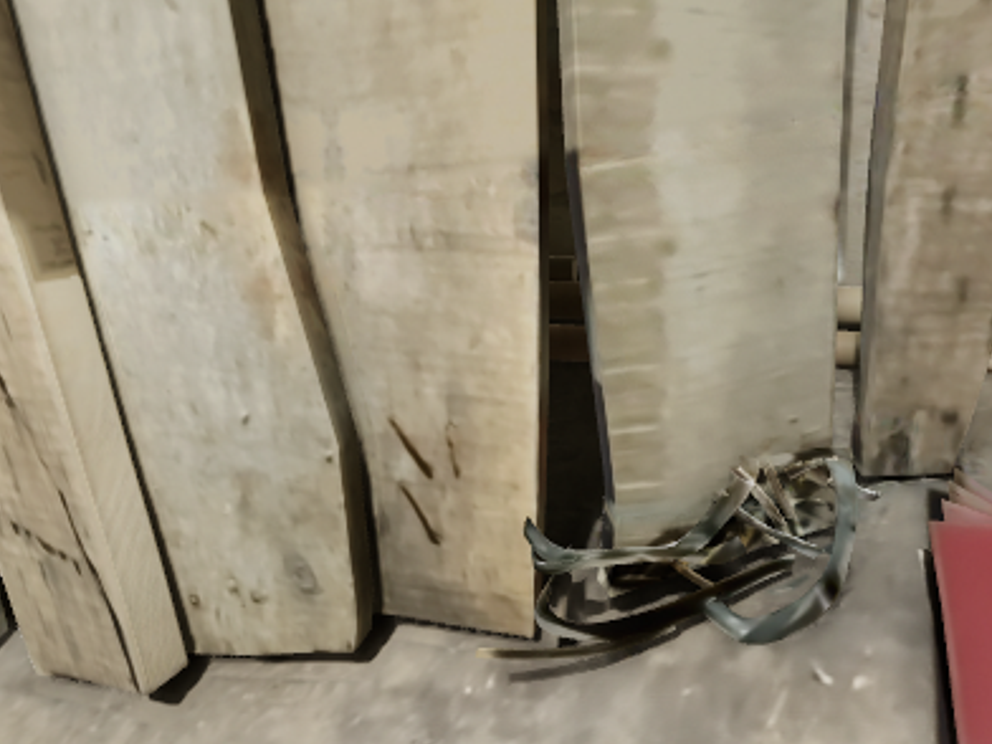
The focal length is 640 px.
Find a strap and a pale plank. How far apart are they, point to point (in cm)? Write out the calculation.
Strap: at (836, 568), depth ~ 29.3 cm
Pale plank: at (180, 241), depth ~ 23.6 cm
Difference across the image ~ 29.5 cm
Depth difference = 29.3 - 23.6 = 5.7 cm
Straight-line distance = sqrt(difference across the image**2 + depth difference**2) = sqrt(29.5**2 + 5.7**2) = 30.0 cm
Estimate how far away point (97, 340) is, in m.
0.25
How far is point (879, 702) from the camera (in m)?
0.26
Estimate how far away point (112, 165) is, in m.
0.23
